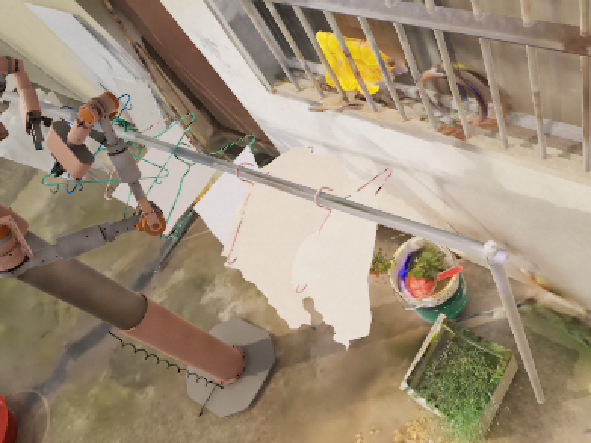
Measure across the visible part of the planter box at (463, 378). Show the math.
Real size: about 42.1 cm
Endpoints: (437, 427), (485, 338)
Apparent size = sqrt((485 - 437)^2 + (427 - 338)^2) = 101 px
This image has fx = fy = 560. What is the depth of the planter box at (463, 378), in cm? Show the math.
Depth = focal length * real size / apparent size = 560 * 42.1 / 101 = 233.4 cm
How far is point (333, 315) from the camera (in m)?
1.680
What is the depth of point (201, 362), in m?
2.678
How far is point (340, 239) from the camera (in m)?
1.476
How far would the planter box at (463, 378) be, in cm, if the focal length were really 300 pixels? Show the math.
Depth = focal length * real size / apparent size = 300 * 42.1 / 101 = 125.0 cm
